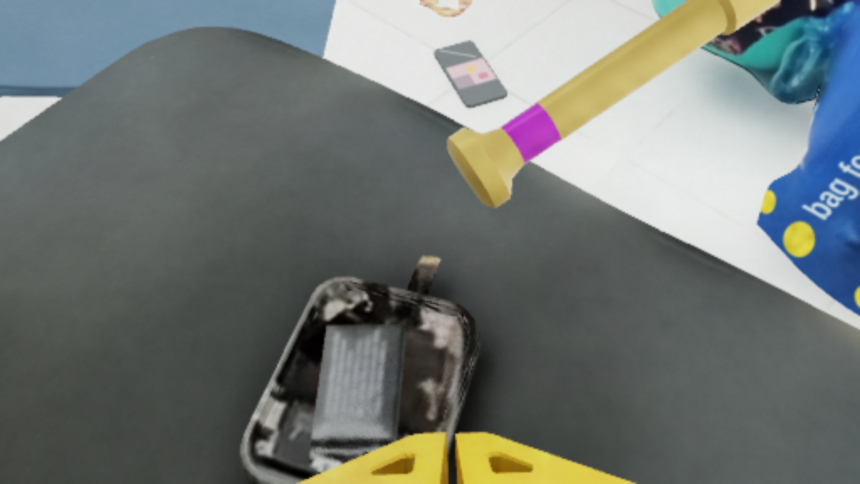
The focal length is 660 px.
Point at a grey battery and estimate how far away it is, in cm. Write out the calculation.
Position in the image: (350, 394)
Opposite edges: (317, 394), (399, 401)
Apparent size = sqrt((399 - 317)^2 + (401 - 394)^2) = 82 px
Real size ≈ 1.5 cm
Distance = focal length * real size / apparent size = 660 * 1.5 / 82 = 12.1 cm
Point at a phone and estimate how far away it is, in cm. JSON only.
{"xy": [476, 78], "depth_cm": 107.2}
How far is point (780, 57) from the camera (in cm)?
99.3
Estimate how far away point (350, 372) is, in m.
0.12
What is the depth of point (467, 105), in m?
1.04
